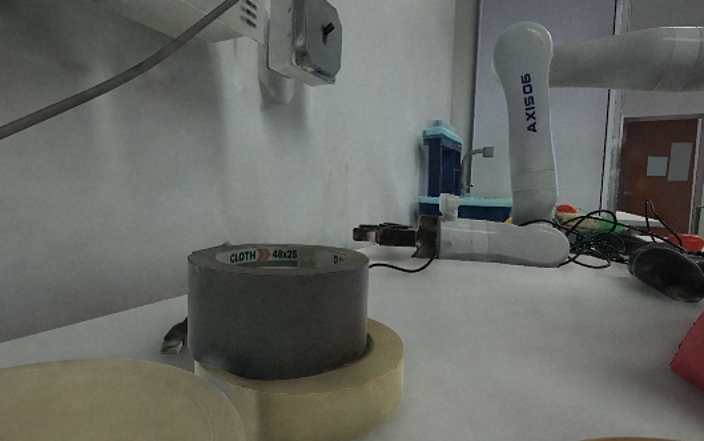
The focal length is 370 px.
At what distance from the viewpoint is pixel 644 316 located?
368 millimetres

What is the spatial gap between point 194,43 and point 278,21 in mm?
123

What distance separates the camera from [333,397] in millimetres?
162

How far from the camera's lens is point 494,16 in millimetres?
1433

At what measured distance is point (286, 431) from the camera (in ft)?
0.523

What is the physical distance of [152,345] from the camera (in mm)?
255

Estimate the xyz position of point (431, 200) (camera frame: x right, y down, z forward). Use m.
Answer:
(0.231, -0.058, 1.078)

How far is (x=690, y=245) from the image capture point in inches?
30.50

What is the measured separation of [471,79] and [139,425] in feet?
5.252

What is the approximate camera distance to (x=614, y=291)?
466 millimetres

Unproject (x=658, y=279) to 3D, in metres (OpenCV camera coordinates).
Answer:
(0.364, 0.070, 0.451)

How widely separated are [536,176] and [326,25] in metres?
0.398

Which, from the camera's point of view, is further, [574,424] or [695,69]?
[695,69]

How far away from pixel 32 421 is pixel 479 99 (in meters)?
1.589

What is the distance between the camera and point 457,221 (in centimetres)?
63.7

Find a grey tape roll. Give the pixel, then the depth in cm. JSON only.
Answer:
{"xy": [230, 324], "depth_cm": 16.9}

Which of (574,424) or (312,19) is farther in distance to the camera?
(312,19)

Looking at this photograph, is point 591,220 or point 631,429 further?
point 591,220
